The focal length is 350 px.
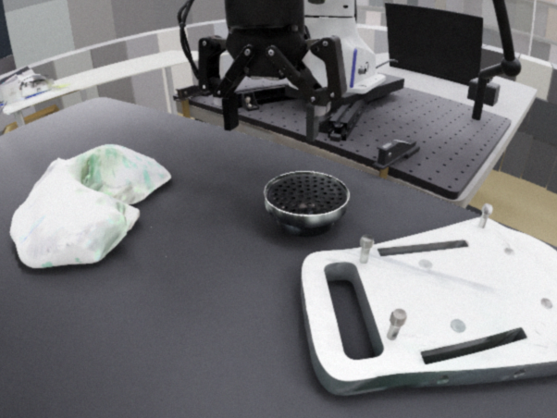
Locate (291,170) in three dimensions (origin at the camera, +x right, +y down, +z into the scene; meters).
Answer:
(0.018, -0.052, 0.480)

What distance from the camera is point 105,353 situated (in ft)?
0.781

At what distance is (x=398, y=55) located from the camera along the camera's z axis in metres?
1.114

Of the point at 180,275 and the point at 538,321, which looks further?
the point at 180,275

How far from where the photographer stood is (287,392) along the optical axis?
0.716 ft

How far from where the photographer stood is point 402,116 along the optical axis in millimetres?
661

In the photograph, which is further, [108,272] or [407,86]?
[407,86]

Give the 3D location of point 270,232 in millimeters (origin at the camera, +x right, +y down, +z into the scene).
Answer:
(-8, 25, 367)

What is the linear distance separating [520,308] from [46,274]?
45.0cm

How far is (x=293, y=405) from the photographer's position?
210mm

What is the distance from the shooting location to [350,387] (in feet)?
0.681

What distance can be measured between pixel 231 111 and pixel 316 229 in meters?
0.154

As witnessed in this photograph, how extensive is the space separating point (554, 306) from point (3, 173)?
2.718 ft

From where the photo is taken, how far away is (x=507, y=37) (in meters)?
0.443

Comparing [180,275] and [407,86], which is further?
[407,86]

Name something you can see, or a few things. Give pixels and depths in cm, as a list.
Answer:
- black screen (451,44): 94.3 cm
- black round perforated dish (318,209): 34.2 cm
- white board (454,315): 24.0 cm

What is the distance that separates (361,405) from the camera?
0.680ft

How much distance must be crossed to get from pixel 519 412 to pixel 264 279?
0.242 m
